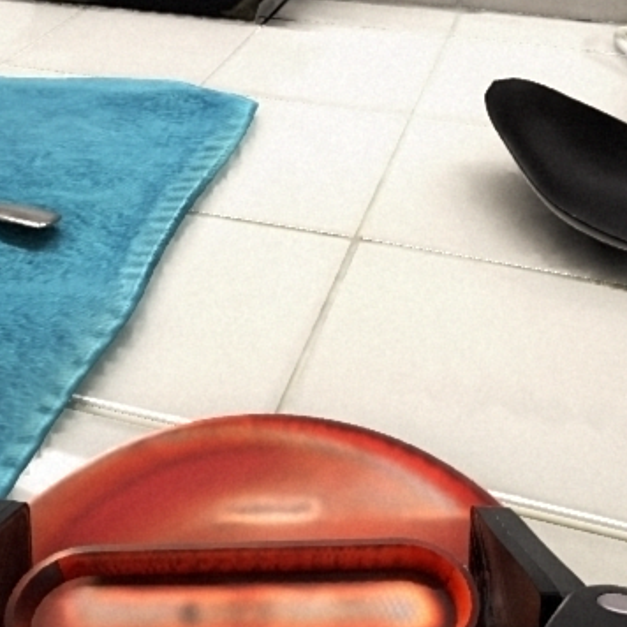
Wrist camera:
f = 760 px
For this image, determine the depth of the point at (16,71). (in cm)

The depth is 40.7 centimeters.

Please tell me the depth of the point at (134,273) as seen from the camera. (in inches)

It's about 10.1 inches away.

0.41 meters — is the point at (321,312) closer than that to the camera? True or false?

true

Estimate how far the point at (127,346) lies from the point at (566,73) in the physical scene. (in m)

~0.289 meters

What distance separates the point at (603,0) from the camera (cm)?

Approximately 45.9 centimeters.

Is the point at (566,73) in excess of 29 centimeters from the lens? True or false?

true

